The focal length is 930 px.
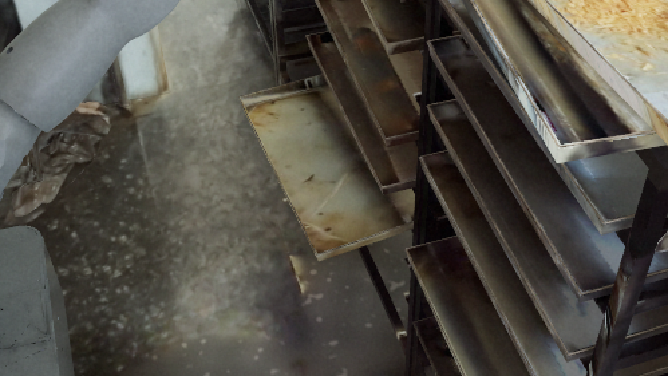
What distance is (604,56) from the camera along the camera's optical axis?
2.735ft

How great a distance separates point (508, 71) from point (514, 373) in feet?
2.148

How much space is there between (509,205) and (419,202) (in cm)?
33.8

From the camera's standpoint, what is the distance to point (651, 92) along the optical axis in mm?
827

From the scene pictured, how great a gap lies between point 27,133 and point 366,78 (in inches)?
25.04

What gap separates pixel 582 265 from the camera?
3.326 ft

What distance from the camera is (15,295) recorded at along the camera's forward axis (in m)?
1.853

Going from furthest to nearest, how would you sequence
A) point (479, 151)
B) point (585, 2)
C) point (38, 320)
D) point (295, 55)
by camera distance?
point (295, 55) > point (38, 320) > point (479, 151) > point (585, 2)

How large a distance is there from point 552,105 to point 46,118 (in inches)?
24.68

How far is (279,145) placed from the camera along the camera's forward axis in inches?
70.82

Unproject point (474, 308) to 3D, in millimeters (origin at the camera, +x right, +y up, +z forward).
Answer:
(227, -194, 1475)

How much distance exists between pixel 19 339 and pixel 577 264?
1.160 meters

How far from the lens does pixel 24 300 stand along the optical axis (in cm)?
184.4

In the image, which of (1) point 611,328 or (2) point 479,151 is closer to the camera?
(1) point 611,328

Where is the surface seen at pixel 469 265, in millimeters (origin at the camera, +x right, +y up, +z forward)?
(228, -130, 1541)

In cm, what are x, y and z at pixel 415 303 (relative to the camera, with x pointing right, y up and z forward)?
(15.5, -21.8, 173.9)

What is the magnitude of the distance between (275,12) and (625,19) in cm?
159.7

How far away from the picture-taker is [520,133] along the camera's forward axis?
1165 mm

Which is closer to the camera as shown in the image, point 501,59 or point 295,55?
point 501,59

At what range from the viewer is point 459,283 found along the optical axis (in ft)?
4.969

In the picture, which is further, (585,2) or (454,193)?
(454,193)

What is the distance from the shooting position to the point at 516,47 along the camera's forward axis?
3.003ft

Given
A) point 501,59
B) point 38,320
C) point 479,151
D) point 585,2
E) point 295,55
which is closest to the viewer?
point 501,59
